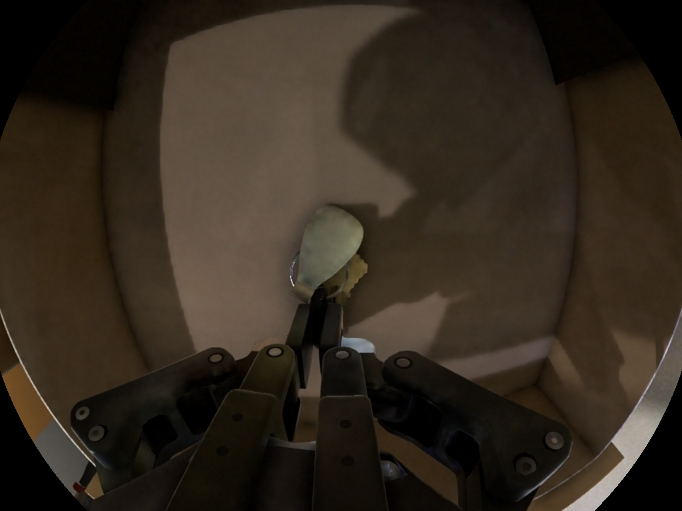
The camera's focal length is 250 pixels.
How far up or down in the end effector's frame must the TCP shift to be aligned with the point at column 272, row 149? Move 83 mm up.
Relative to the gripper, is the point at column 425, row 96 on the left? Nope.
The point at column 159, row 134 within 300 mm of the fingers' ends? Yep.
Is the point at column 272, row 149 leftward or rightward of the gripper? Left, I think.
